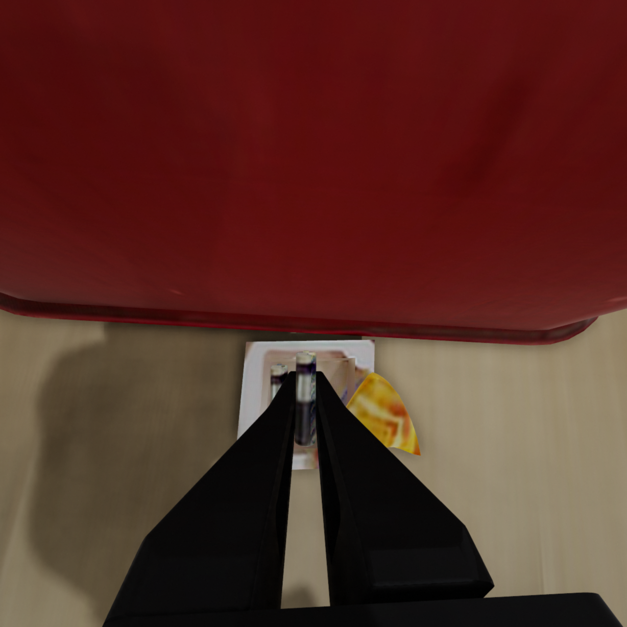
> Find the depth of the surface at [429, 184]. In inches, please.
1.6 in
> Find the depth of the surface at [385, 332]. In inches, please.
5.4 in
> Find the depth of the surface at [530, 317]. In inches, please.
4.4 in
